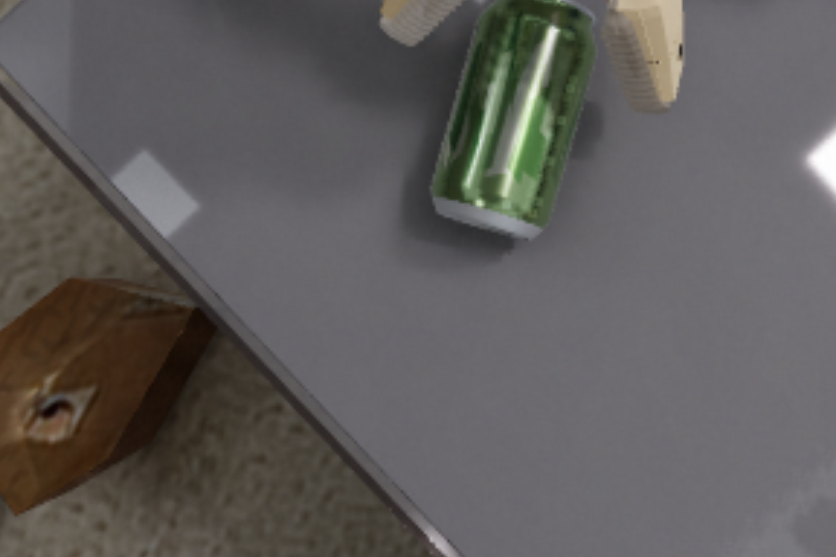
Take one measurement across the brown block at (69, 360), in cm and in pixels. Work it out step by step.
Physical size ≈ 22.1 cm
Opposite edges: (29, 308), (137, 449)
Apparent size = √((137 - 29)² + (449 - 308)²) = 178 px
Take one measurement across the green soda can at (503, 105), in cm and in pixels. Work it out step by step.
Physical size ≈ 6.5 cm
Opposite edges: (456, 92), (577, 127)
Apparent size = √((577 - 456)² + (127 - 92)²) = 126 px
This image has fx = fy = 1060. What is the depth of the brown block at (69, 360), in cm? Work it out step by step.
Distance from the camera = focal length × physical size / apparent size = 1060 × 22.1 / 178 = 131.6 cm
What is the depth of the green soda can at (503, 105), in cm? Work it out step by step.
Distance from the camera = focal length × physical size / apparent size = 1060 × 6.5 / 126 = 54.7 cm
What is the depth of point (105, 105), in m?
0.58
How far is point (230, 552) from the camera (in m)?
1.45
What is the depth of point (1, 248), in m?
1.42
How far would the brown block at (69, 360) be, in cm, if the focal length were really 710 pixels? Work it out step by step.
Distance from the camera = focal length × physical size / apparent size = 710 × 22.1 / 178 = 88.2 cm
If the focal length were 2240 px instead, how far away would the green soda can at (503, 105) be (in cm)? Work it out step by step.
Distance from the camera = focal length × physical size / apparent size = 2240 × 6.5 / 126 = 115.6 cm
